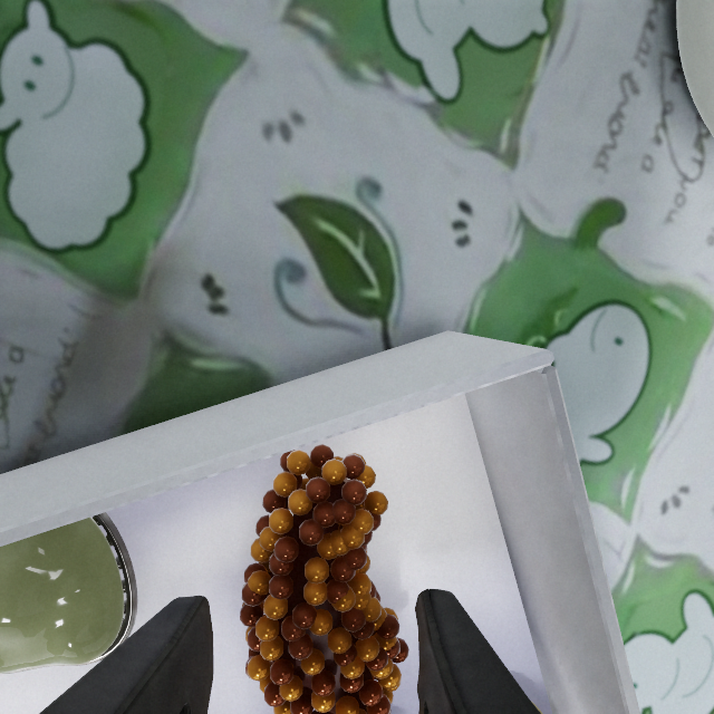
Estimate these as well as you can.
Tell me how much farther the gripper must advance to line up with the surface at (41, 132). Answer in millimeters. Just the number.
34
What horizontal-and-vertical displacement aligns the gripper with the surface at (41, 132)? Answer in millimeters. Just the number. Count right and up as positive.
-44, 69
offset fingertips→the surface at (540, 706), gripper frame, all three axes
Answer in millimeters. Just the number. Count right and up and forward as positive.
41, -33, 12
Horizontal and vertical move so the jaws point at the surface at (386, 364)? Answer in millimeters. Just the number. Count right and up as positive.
11, 37
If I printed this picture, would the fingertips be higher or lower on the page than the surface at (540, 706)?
higher
